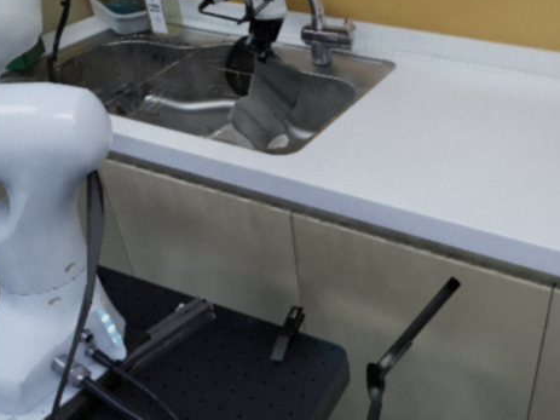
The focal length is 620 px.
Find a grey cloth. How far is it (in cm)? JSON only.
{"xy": [250, 110], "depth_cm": 137.5}
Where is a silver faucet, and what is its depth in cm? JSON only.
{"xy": [317, 38], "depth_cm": 147.2}
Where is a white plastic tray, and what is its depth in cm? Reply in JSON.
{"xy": [130, 24], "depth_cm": 168.5}
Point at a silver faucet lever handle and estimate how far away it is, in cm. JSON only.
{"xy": [347, 32], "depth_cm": 140.1}
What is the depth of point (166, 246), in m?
1.375
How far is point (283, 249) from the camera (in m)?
1.202
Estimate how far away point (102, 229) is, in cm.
70.3
